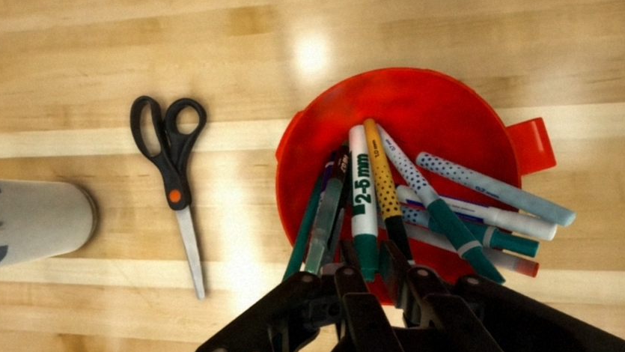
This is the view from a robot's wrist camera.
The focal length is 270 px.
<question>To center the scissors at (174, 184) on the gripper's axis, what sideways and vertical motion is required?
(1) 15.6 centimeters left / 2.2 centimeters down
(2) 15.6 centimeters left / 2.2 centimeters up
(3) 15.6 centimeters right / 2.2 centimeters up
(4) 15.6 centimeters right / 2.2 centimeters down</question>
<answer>2</answer>
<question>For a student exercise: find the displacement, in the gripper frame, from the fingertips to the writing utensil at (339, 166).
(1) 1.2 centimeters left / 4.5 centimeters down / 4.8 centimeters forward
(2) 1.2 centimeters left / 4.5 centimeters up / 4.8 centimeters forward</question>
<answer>2</answer>
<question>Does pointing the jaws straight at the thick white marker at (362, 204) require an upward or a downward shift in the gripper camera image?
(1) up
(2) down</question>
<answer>1</answer>
